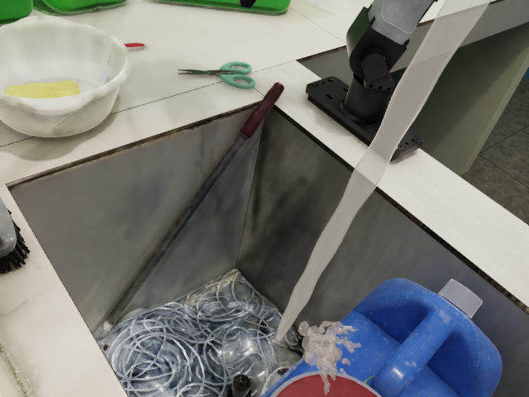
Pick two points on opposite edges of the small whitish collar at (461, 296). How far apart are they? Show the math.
Physical size ≈ 2.2 cm
Endpoints: (455, 305), (467, 288)
Apparent size = sqrt((467 - 455)^2 + (305 - 288)^2) = 21 px
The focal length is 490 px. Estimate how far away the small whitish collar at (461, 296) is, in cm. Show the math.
Distance = focal length * physical size / apparent size = 490 * 2.2 / 21 = 51.3 cm
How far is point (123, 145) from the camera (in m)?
0.66
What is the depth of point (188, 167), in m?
0.76
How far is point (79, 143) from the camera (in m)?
0.65
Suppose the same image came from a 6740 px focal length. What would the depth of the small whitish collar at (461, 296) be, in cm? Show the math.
Distance = focal length * physical size / apparent size = 6740 * 2.2 / 21 = 706.1 cm
